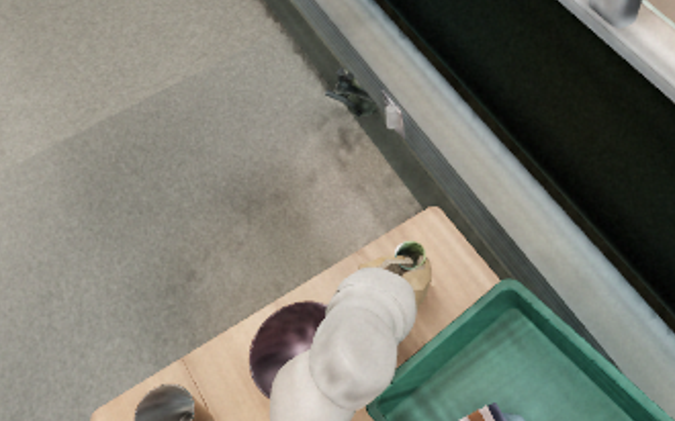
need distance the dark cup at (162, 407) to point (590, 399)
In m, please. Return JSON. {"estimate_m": 0.56}
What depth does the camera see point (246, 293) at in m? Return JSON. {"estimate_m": 1.46}
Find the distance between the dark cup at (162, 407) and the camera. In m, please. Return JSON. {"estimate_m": 0.83}
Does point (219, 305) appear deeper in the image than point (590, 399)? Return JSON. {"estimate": true}
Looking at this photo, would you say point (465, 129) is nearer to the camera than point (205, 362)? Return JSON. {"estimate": false}
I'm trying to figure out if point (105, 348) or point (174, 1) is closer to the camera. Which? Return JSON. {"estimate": "point (105, 348)"}
